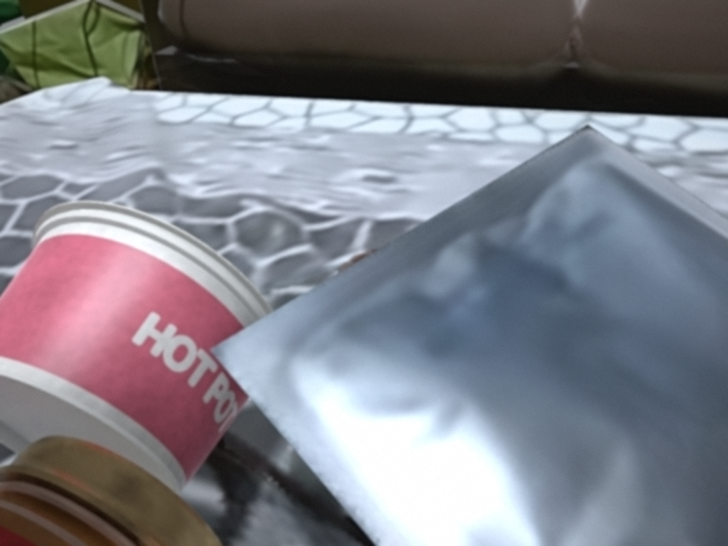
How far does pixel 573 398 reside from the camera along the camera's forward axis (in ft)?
0.341

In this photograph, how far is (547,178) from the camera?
0.157 m

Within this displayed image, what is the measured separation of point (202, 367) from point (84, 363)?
0.92 inches

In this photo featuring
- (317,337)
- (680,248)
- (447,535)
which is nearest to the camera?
(447,535)

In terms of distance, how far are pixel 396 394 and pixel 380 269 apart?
31 mm

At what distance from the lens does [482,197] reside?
0.487 ft

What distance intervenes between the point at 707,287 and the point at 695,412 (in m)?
0.035

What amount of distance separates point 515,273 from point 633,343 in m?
0.026

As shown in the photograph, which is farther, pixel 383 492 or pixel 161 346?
pixel 161 346

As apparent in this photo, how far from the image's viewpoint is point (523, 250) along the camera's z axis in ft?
0.430

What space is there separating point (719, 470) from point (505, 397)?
3.4 cm

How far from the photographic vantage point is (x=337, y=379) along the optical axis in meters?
0.107

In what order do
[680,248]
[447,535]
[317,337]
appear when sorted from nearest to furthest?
[447,535] < [317,337] < [680,248]

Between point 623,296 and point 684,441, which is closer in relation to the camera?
point 684,441

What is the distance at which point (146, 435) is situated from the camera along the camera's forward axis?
0.117 metres

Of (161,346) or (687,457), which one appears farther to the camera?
(161,346)

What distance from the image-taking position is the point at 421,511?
0.094 meters

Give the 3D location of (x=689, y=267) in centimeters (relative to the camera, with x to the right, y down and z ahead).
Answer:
(7.0, -0.1, 13.1)

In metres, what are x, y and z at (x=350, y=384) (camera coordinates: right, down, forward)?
(-0.002, 0.020, 0.106)

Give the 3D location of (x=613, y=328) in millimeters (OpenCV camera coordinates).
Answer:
(47, 10, 115)

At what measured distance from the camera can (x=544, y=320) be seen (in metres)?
0.115

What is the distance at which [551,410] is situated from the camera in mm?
102

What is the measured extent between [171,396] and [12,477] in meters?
0.030
